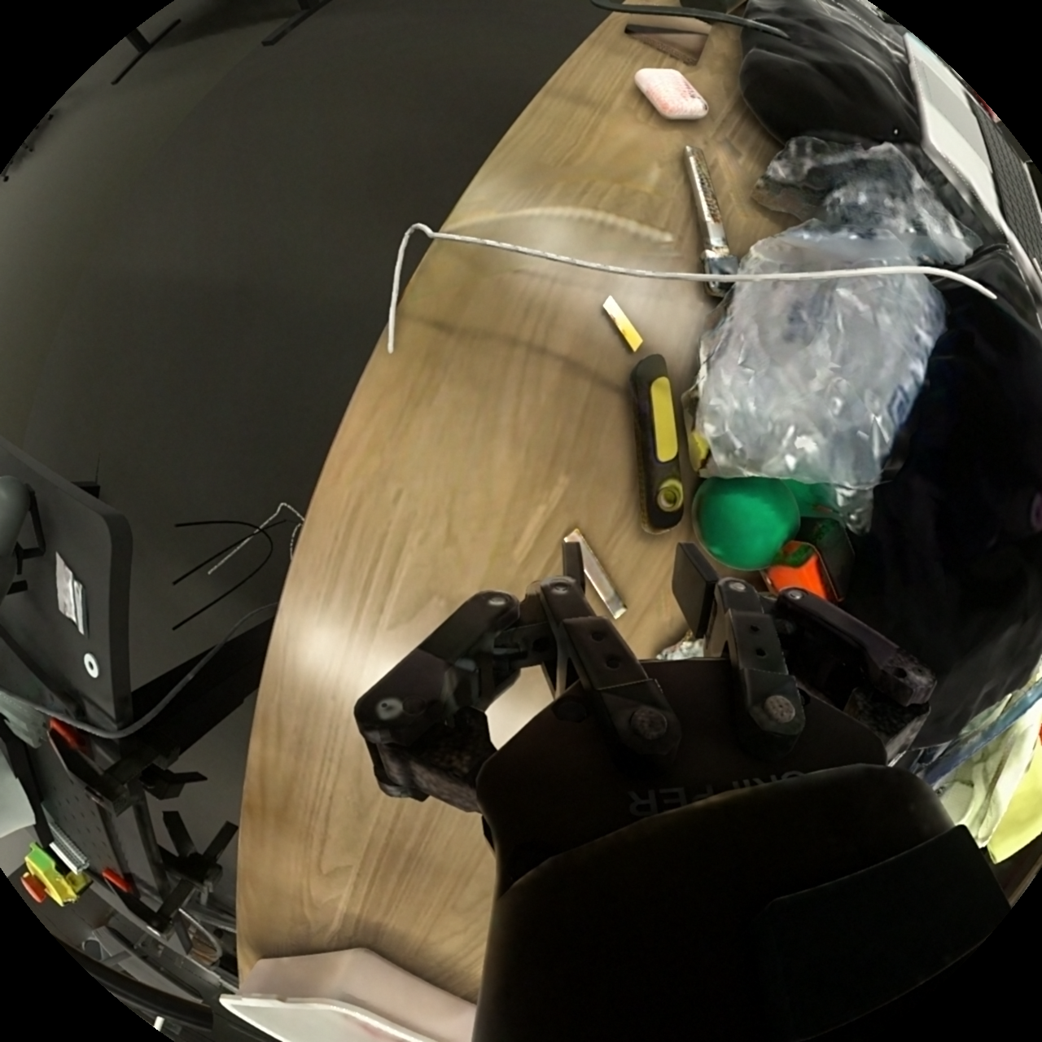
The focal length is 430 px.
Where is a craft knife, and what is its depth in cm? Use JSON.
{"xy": [659, 438], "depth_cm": 22.7}
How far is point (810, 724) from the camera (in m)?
0.07
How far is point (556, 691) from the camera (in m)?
0.11
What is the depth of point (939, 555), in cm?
13.1
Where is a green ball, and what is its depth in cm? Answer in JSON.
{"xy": [730, 522], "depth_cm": 21.4}
